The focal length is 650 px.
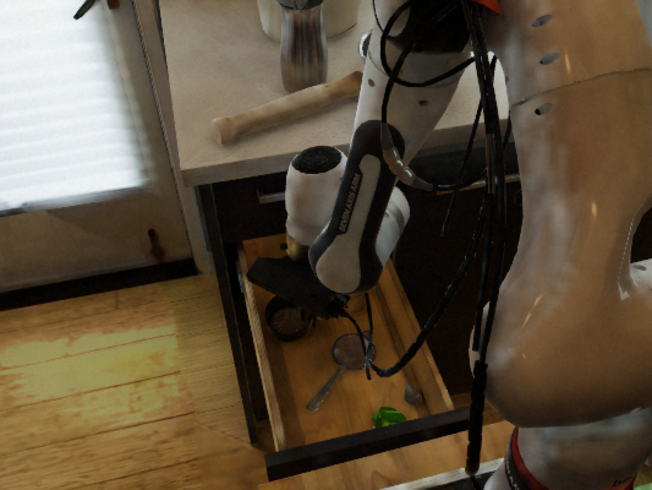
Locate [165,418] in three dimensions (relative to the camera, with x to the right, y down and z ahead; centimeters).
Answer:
(-42.7, 46.1, 173.9)

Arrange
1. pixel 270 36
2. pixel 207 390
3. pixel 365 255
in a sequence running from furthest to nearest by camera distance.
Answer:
pixel 207 390 → pixel 270 36 → pixel 365 255

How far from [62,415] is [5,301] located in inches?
19.16

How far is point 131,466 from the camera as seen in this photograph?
5.400 ft

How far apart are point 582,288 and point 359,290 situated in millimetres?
414

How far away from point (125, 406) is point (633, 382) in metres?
1.551

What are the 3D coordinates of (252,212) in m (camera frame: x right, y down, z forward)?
(-0.128, -0.056, 1.137)

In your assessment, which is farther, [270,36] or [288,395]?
[270,36]

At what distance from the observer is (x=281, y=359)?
1.136 m

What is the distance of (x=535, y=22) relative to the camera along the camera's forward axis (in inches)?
19.13

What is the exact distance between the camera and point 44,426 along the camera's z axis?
5.669 feet

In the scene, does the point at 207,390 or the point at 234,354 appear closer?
the point at 234,354

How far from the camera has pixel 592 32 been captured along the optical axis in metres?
0.460

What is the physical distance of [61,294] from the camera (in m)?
2.043

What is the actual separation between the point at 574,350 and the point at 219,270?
0.849 meters

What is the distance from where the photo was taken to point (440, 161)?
108.9 cm

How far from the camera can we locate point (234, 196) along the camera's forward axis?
1103 mm
